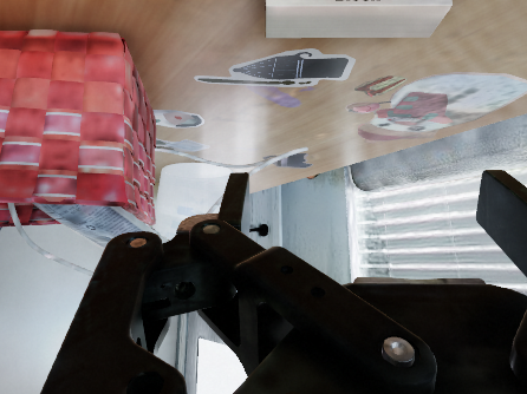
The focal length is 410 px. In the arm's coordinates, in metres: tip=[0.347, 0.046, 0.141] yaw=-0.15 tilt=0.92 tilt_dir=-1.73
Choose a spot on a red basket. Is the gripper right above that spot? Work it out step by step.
Red basket: at (20, 104)
Spot straight below the gripper: (343, 9)
Gap right in the picture ≈ -0.151 m
Gap up in the picture ≈ -0.007 m
Picture right, in the arm's axes = (cos(yaw), sin(yaw)) = (cos(-0.15), sin(-0.15)) = (0.989, -0.149)
Picture up, in the arm's axes = (-sin(yaw), cos(yaw)) = (0.149, 0.989)
Move = gap right × picture right + gap up × picture up = -0.151 × (0.989, -0.149) + (-0.007) × (0.149, 0.989) = (-0.150, 0.016) m
Target = tip + move = (0.347, 0.046) + (-0.150, 0.016) = (0.197, 0.062) m
Distance to move = √((-0.150)² + 0.016²) = 0.151 m
Lined up (within 0.02 m)? 0.151 ≥ 0.02, so no
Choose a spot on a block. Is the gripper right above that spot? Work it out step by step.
Block: at (299, 14)
Spot straight below the gripper: (343, 9)
Gap right in the picture ≈ -0.021 m
Gap up in the picture ≈ 0.019 m
Picture right, in the arm's axes = (cos(yaw), sin(yaw)) = (cos(-0.15), sin(-0.15)) = (0.989, -0.149)
Picture up, in the arm's axes = (-sin(yaw), cos(yaw)) = (0.149, 0.989)
Move = gap right × picture right + gap up × picture up = -0.021 × (0.989, -0.149) + 0.019 × (0.149, 0.989) = (-0.018, 0.022) m
Target = tip + move = (0.347, 0.046) + (-0.018, 0.022) = (0.329, 0.068) m
Distance to move = √((-0.018)² + 0.022²) = 0.028 m
Lined up (within 0.02 m)? 0.028 ≥ 0.02, so no
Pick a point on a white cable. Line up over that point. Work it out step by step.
White cable: at (251, 165)
Spot straight below the gripper: (343, 9)
Gap right in the picture ≈ -0.058 m
Gap up in the picture ≈ -0.238 m
Picture right, in the arm's axes = (cos(yaw), sin(yaw)) = (cos(-0.15), sin(-0.15)) = (0.989, -0.149)
Picture up, in the arm's axes = (-sin(yaw), cos(yaw)) = (0.149, 0.989)
Move = gap right × picture right + gap up × picture up = -0.058 × (0.989, -0.149) + (-0.238) × (0.149, 0.989) = (-0.093, -0.227) m
Target = tip + move = (0.347, 0.046) + (-0.093, -0.227) = (0.254, -0.181) m
Distance to move = √((-0.093)² + (-0.227)²) = 0.245 m
Lined up before the move (within 0.02 m)? 0.245 ≥ 0.02, so no
